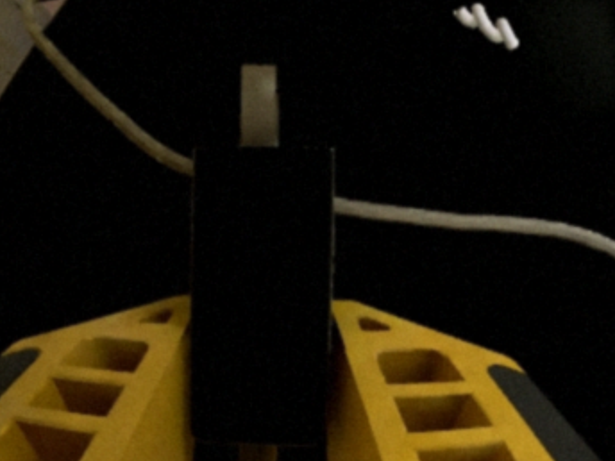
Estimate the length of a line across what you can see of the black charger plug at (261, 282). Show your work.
True size: about 2.2 cm
Opposite edges: (191, 281), (332, 283)
Size in the image = sqrt((332 - 191)^2 + (283 - 281)^2) = 141 px
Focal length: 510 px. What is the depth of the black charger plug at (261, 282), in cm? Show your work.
Distance from the camera = focal length * true size / size in the image = 510 * 2.2 / 141 = 8.0 cm
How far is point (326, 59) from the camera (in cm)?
11.9
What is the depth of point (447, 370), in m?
0.07
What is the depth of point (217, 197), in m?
0.08
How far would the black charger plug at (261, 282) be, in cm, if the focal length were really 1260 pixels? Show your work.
Distance from the camera = focal length * true size / size in the image = 1260 * 2.2 / 141 = 19.7 cm
